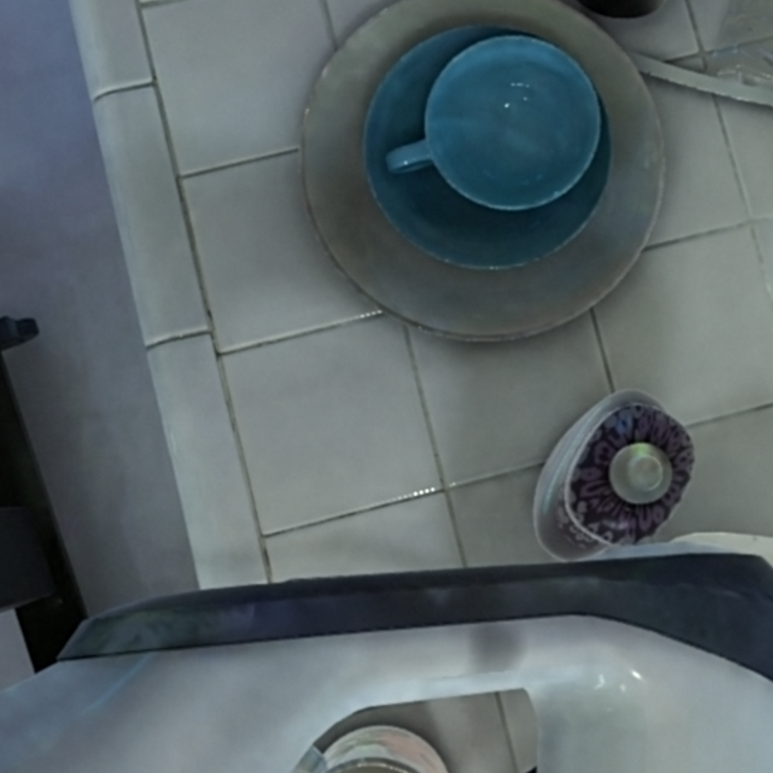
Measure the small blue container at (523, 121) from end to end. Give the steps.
True size ~ 10.1 cm
Endpoints: (430, 93), (595, 152)
Size in pixels = sqrt((595 - 430)**2 + (152 - 93)**2) = 175 px
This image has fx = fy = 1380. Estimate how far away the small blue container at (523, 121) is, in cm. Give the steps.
Distance from the camera = focal length * true size / size in pixels = 1380 * 10.1 / 175 = 79.6 cm
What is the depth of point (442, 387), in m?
0.830
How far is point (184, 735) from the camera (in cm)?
34.9
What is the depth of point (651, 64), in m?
0.854
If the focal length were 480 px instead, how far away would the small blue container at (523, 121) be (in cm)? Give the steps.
Distance from the camera = focal length * true size / size in pixels = 480 * 10.1 / 175 = 27.7 cm
